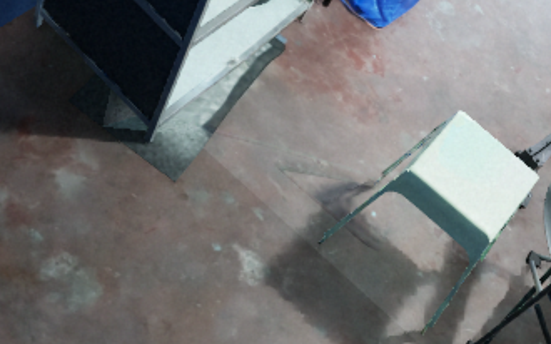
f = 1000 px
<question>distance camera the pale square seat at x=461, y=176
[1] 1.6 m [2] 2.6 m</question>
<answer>2</answer>
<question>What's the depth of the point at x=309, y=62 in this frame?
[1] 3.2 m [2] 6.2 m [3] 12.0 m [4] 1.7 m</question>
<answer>1</answer>
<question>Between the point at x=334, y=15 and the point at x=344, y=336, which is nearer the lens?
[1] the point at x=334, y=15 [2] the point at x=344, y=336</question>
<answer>2</answer>
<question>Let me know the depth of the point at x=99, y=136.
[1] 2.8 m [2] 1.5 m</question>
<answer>1</answer>
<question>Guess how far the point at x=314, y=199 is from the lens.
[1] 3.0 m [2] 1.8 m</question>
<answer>1</answer>
